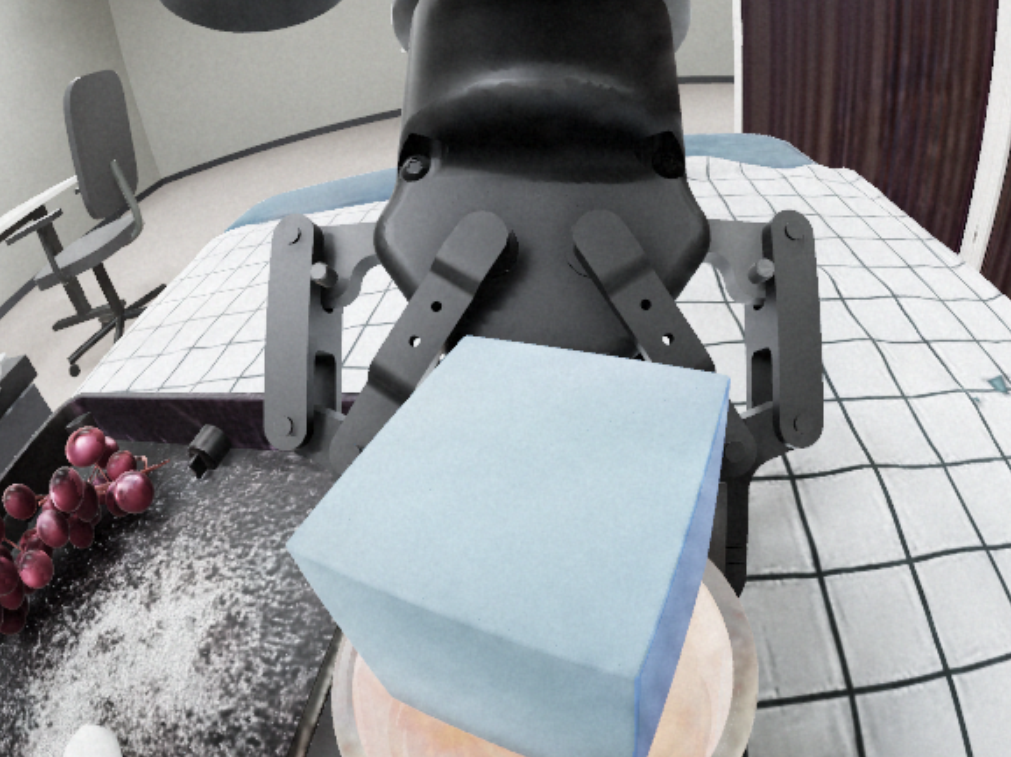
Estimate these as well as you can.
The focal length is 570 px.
How far is it from the light blue block at (528, 519) over to the dark red grapes at (30, 561)? [centimeters] No need to be exact.
=> 26 centimetres
Jaw opening for the light blue block? [centimeters] No need to be exact.
=> 5 centimetres
nearer the camera? the dark red grapes or the light blue block
=> The light blue block
